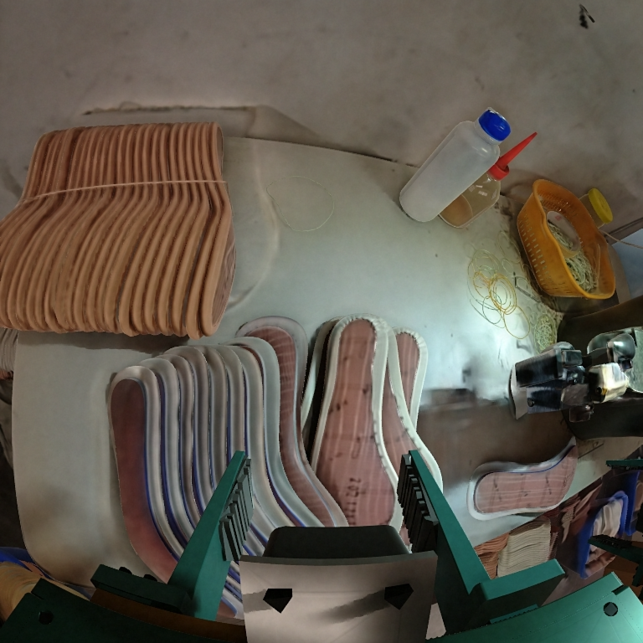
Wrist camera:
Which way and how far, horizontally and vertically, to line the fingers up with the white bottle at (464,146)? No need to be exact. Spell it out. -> Right by fourteen centimetres; up by twenty-one centimetres
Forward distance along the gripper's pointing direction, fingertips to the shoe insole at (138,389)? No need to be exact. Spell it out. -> Ten centimetres
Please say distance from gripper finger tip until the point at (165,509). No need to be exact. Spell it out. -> Sixteen centimetres
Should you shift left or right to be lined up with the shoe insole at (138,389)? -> Left
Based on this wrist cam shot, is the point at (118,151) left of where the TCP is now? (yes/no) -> Yes
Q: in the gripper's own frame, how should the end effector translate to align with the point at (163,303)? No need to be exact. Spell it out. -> Left by twelve centimetres; up by six centimetres
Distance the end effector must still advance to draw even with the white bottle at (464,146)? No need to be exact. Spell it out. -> Eighteen centimetres
